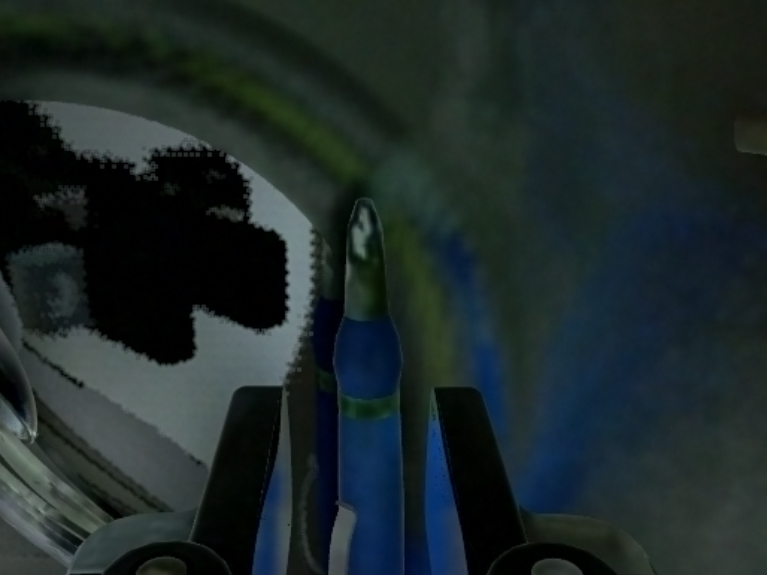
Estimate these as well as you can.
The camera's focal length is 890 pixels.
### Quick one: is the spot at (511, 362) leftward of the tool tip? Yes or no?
No

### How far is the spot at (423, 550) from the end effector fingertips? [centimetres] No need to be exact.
6

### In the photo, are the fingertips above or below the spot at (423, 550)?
Above

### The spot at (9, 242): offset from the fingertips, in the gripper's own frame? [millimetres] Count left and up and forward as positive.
(50, 24, 16)

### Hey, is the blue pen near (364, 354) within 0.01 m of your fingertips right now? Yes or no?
No

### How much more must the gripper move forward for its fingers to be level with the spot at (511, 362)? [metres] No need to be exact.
0.03

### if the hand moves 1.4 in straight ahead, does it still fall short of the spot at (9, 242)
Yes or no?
No

